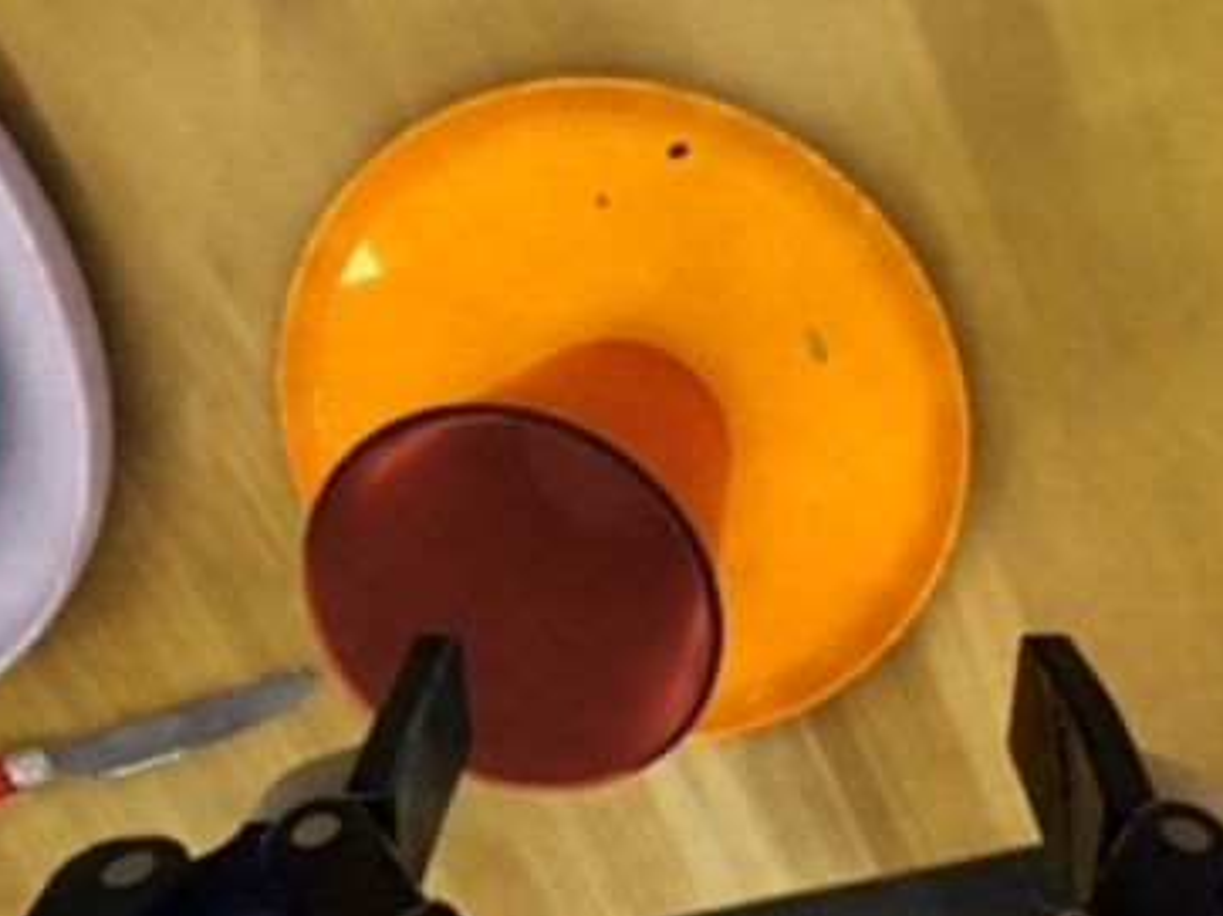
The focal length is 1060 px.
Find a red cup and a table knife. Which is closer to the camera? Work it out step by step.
Red cup: pixel (545, 599), depth ≈ 25.2 cm
Table knife: pixel (231, 714), depth ≈ 33.1 cm
Compare the depths: 25.2 < 33.1
Closer to the camera: red cup
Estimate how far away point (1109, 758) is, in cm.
13.4
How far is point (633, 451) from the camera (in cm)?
19.0
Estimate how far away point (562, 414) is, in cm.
19.0
